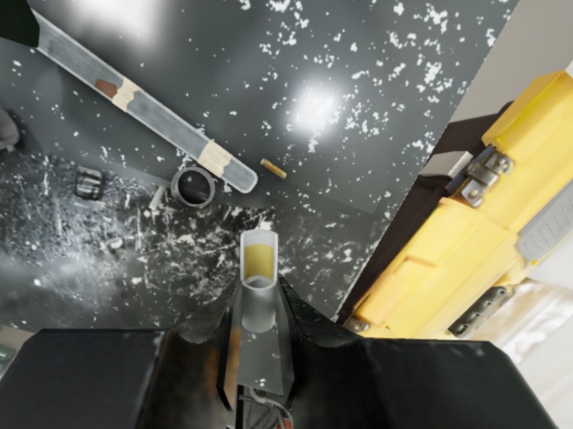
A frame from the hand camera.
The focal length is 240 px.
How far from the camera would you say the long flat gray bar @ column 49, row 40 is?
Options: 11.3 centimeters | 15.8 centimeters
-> 15.8 centimeters
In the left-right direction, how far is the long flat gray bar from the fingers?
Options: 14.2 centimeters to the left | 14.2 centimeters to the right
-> 14.2 centimeters to the left
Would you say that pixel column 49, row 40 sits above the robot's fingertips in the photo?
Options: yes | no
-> yes
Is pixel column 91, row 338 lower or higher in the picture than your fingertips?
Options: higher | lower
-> lower
